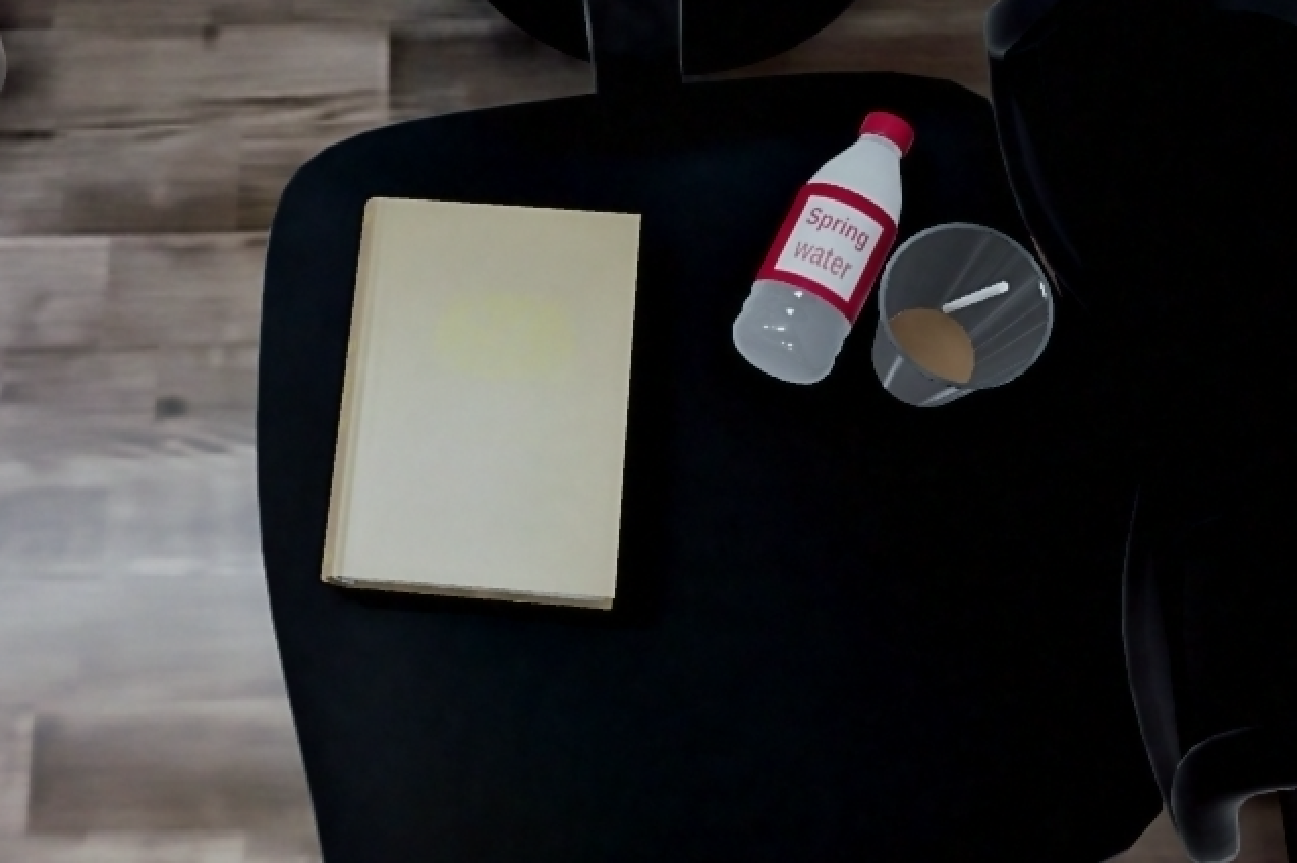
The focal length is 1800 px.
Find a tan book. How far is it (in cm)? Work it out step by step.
Location: (467, 308)
Edge pixels: (467, 598), (497, 205)
Apparent size = √((497 − 467)² + (598 − 205)²) = 394 px
Real size ≈ 22.7 cm
Distance = focal length × real size ÷ apparent size = 1800 × 22.7 ÷ 394 = 103.7 cm
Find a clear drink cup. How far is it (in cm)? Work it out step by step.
Location: (976, 334)
Edge pixels: (875, 337), (1046, 278)
Apparent size = √((1046 − 875)² + (337 − 278)²) = 181 px
Real size ≈ 9.8 cm
Distance = focal length × real size ÷ apparent size = 1800 × 9.8 ÷ 181 = 97.5 cm
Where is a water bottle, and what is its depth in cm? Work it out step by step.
Location: (835, 285)
Edge pixels: (768, 374), (886, 138)
Apparent size = √((886 − 768)² + (374 − 138)²) = 264 px
Real size ≈ 15.8 cm
Distance = focal length × real size ÷ apparent size = 1800 × 15.8 ÷ 264 = 107.7 cm
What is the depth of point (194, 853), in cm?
140.4
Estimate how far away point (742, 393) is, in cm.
106.9
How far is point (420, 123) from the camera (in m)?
1.13
